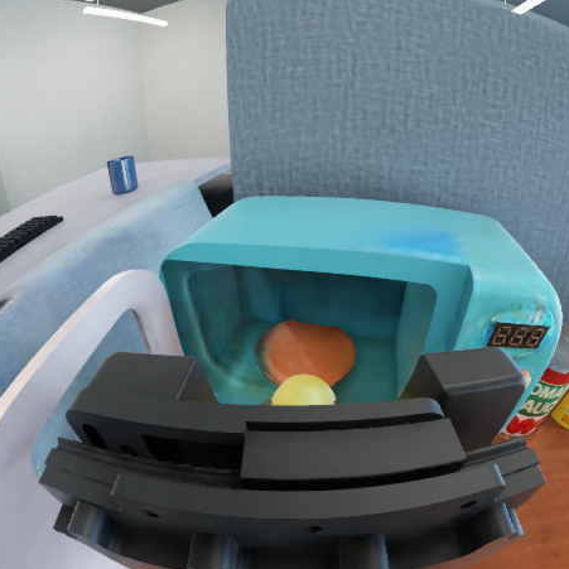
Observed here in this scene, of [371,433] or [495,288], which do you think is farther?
[495,288]

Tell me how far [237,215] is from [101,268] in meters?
0.150

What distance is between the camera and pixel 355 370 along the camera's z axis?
0.757ft

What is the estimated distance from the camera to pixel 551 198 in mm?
172

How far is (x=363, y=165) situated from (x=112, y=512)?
227 mm

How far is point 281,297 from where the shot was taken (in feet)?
0.866

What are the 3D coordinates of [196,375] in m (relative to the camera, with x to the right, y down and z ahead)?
(-0.015, 0.016, 0.050)

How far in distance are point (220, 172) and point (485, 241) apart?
953 mm

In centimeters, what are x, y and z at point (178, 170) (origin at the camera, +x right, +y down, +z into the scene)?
(-36.0, -38.0, 94.2)

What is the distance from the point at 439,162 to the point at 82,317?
231mm

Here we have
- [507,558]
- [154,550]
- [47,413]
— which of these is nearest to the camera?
[154,550]

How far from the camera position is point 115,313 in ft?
0.383

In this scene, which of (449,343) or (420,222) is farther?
(420,222)

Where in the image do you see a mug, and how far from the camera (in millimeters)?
(120,179), 709 millimeters

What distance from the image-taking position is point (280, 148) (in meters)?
0.212

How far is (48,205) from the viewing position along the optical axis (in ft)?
2.511

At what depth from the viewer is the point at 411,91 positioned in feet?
0.548

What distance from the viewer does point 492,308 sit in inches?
4.25

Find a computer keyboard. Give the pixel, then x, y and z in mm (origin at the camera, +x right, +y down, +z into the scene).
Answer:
(19, 241), at (-567, -89, 477)
